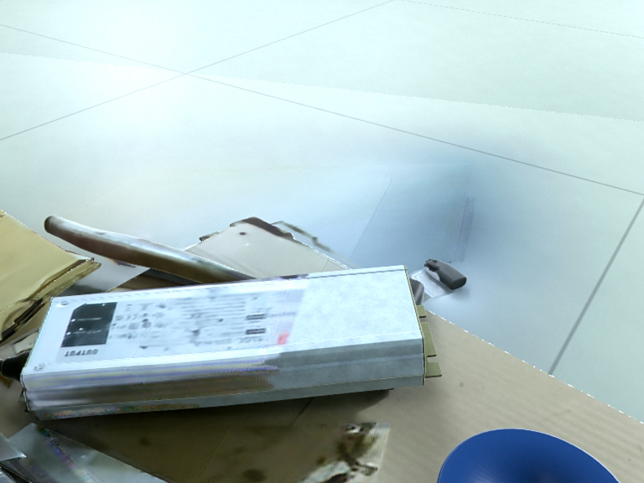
### What is the depth value of the white electronic box at (93,370)? Answer in cm. No need to be exact. Digits only.
33

### The point at (451,183) is further than the point at (244,253) by how much? Answer in cm. No need to be exact. Digits only.
14

### distance camera the point at (313,23)
Answer in cm. No need to be exact. Digits only.
113

### How far is the white electronic box at (93,370) away from the point at (558,396)? Answer in cm. No need to be exact. Digits only.
26

### Tell me if the point at (447,363) is farther away than the point at (490,460). (Y/N)
Y

### What distance separates the point at (558,396) from the camera? Answer in cm. No need to be exact. Digits only.
38

